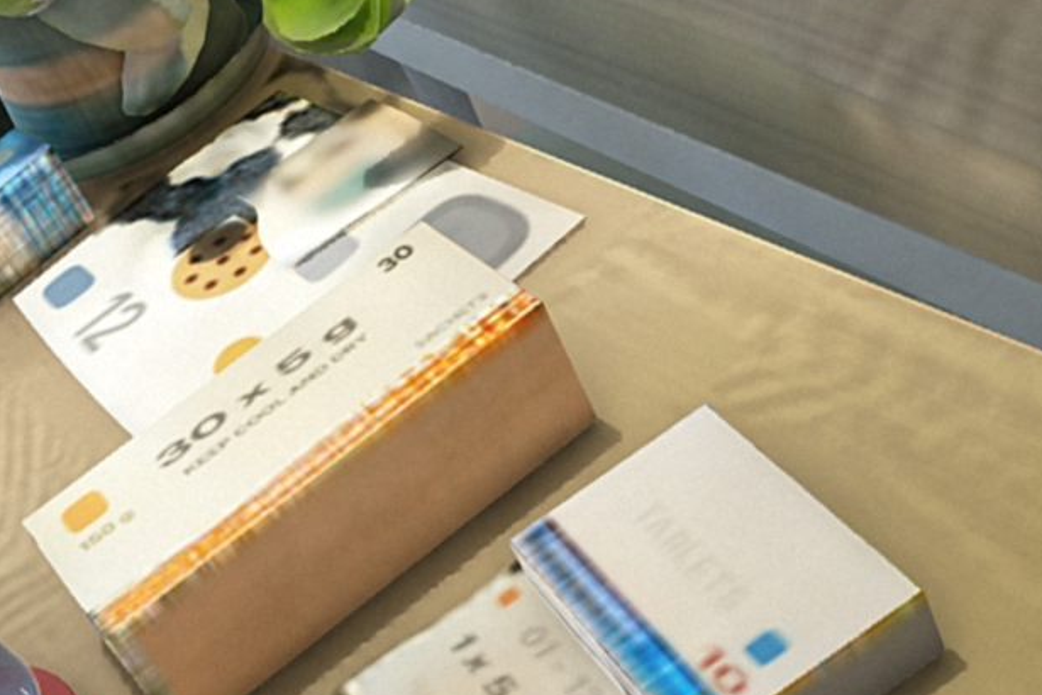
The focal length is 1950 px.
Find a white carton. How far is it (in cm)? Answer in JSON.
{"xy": [182, 592], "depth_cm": 56.7}
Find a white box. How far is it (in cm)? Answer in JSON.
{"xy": [803, 638], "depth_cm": 48.7}
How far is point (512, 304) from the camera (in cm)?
59.2
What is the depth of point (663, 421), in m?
0.604
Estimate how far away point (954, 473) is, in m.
0.537
